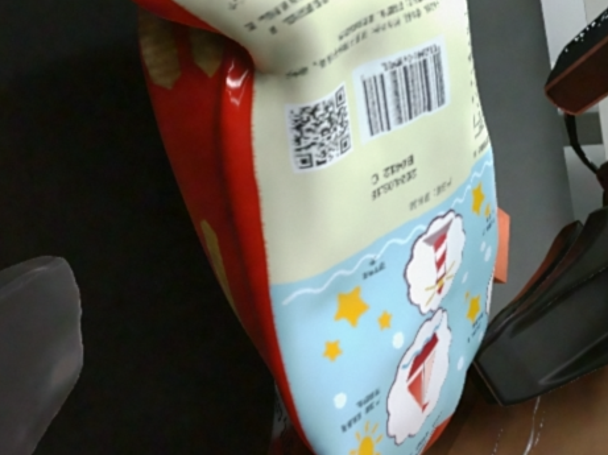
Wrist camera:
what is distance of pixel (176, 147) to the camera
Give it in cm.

21.3 centimeters.

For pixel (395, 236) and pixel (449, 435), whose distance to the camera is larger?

Pixel (449, 435).

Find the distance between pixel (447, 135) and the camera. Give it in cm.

22.2 centimeters.

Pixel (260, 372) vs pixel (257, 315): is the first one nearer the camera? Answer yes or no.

No.

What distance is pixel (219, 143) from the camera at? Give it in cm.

19.5 centimeters.

